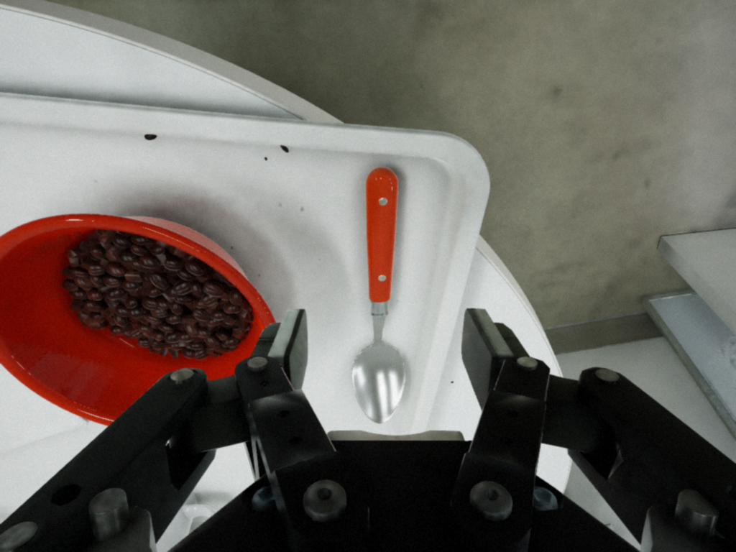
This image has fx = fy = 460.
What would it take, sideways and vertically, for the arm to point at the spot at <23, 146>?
Left by 18.9 centimeters, up by 6.0 centimeters.
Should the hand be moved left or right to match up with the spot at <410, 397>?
Right.
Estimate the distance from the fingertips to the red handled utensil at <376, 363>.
~16.8 centimeters.
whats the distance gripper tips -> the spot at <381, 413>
~18.5 centimeters.
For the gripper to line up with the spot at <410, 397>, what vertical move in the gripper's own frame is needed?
Down by 12.7 centimeters.
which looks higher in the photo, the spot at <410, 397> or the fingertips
The fingertips.
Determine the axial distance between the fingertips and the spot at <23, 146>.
~9.5 centimeters.
